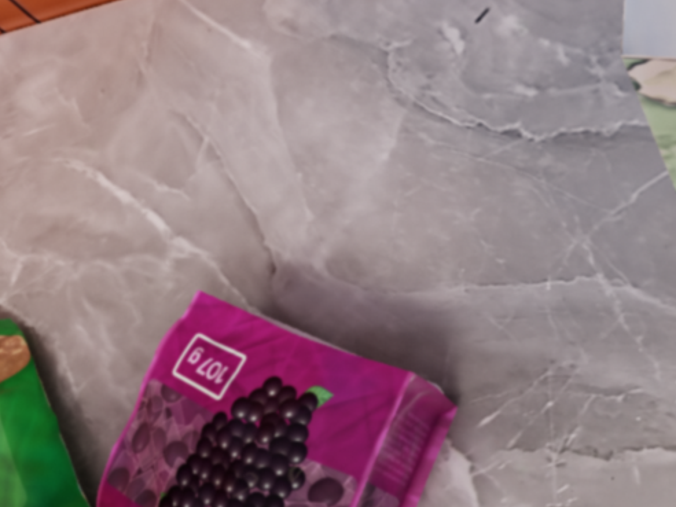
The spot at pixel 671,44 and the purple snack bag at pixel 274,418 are 24.7 centimeters apart.
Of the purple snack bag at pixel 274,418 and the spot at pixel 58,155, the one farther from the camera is the spot at pixel 58,155.
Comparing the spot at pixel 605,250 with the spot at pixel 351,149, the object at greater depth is the spot at pixel 351,149.
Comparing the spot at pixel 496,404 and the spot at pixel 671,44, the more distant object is the spot at pixel 496,404.
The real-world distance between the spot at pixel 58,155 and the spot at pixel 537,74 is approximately 32.1 centimeters.
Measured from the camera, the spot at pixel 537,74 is 52.0 centimeters away.
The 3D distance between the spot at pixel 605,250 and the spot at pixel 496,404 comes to 8.6 centimeters.
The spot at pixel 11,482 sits 52.1 centimeters from the camera.
